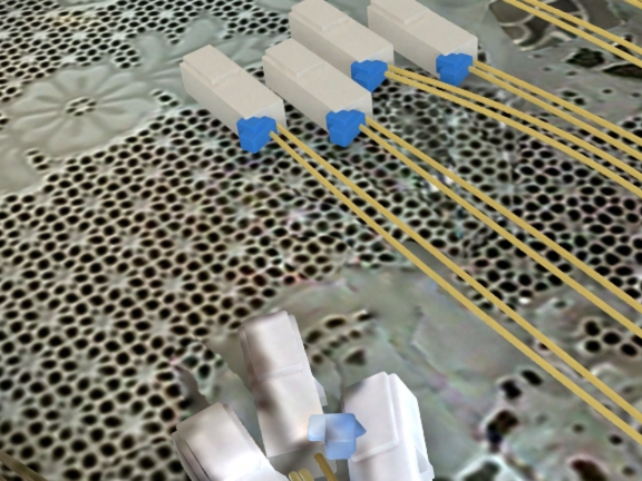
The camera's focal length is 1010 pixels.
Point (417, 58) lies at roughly 24.6 cm from the camera.
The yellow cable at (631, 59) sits 22.8 cm from the camera.
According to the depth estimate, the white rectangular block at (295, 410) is 16.4 cm from the camera.
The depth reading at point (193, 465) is 15.6 cm.
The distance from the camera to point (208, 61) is 24.1 cm.
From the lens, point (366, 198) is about 20.4 cm away.
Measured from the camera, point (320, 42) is 24.9 cm away.
